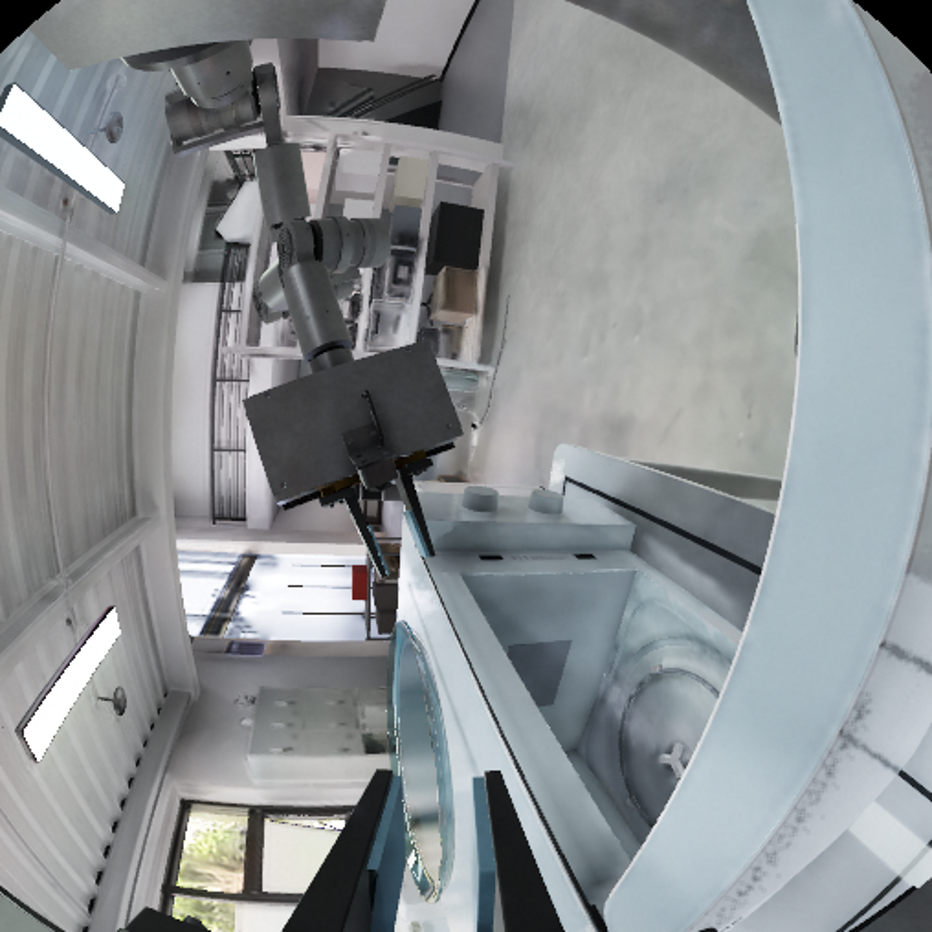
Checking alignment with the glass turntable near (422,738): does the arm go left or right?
I'm going with left.
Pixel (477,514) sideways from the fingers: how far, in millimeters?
Maybe 25mm right.
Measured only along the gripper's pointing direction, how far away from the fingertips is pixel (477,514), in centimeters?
That'd be 33cm.
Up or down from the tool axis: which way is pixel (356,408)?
Move the gripper up.
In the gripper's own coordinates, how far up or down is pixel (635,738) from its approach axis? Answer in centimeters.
Go 13cm down.
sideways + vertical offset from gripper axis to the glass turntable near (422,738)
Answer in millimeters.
Go 21mm left and 70mm down.
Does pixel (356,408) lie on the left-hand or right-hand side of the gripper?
Easy: left.
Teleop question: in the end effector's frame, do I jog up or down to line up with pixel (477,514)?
Move the gripper up.
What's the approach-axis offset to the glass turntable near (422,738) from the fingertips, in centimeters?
22cm.
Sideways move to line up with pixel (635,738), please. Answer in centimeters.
About 19cm right, I think.
